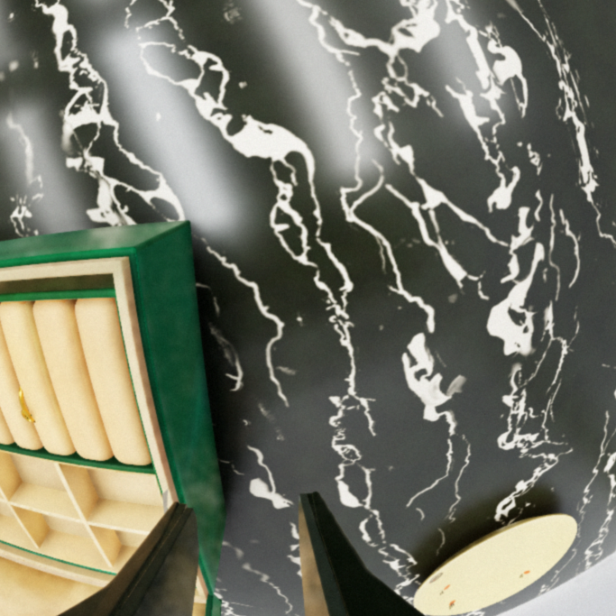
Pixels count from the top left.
Tell me the distance from the camera to pixel (437, 123). Give it in m. Just the number.
0.133
For this image, determine the depth of the yellow plate at (455, 582). Give it in m. Just the number.
0.247
What is the true 3D distance from pixel (490, 519) to pixel (68, 87) (m)? Just the number.
0.357
Calculate the distance from the yellow plate at (455, 582) to pixel (193, 0). Give it in m. Just the number.
0.426
In terms of distance to the camera, which is greater: pixel (490, 519) or pixel (20, 60)?
pixel (490, 519)
Please compute the straight-line distance between pixel (425, 610) and pixel (115, 243). Give it in m. Just the number.
0.355
Report the depth value at pixel (193, 0). Give it in m. Just the number.
0.109
Is pixel (68, 87) more than 0.2 m from where the picture was taken? Reply YES or NO.
NO
